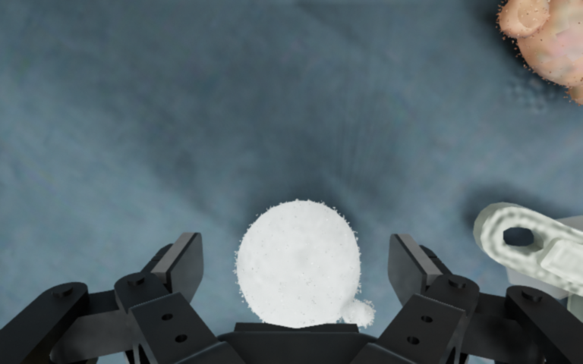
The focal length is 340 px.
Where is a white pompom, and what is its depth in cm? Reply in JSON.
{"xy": [297, 241], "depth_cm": 13.5}
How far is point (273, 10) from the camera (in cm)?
16.0
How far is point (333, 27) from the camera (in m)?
0.161
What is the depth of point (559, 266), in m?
0.155
